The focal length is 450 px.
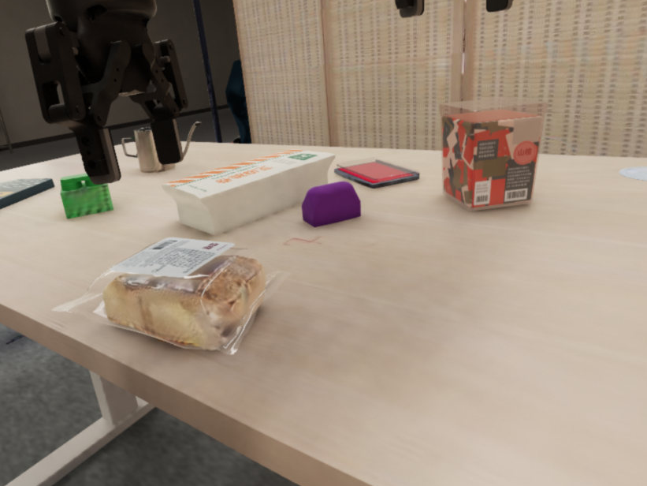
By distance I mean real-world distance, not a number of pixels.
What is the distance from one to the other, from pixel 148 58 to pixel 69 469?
1.119m

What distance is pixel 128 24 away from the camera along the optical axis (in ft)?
1.079

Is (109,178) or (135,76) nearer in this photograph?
(109,178)

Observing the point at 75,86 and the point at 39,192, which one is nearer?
the point at 75,86

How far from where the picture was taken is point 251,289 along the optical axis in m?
0.331

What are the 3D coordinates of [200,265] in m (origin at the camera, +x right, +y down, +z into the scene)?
(-0.087, 0.015, 0.315)

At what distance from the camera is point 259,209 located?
553 mm

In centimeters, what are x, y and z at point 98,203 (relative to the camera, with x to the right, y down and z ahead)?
(-31.8, -5.7, 62.4)

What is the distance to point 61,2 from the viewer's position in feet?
0.946

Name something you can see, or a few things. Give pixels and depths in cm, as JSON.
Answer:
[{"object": "bread", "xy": [199, 276], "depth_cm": 30.9}, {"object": "green toy block", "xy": [87, 200], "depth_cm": 61.5}, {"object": "red patterned container", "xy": [487, 160], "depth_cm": 50.8}]

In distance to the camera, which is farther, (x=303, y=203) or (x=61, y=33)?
(x=303, y=203)

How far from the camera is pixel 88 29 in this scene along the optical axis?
11.47 inches

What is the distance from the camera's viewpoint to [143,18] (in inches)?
13.22

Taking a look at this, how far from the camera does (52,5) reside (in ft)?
0.963

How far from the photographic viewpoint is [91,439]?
114.0 centimetres

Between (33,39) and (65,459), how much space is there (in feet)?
3.720

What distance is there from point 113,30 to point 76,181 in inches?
13.90

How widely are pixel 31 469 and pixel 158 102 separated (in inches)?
42.74
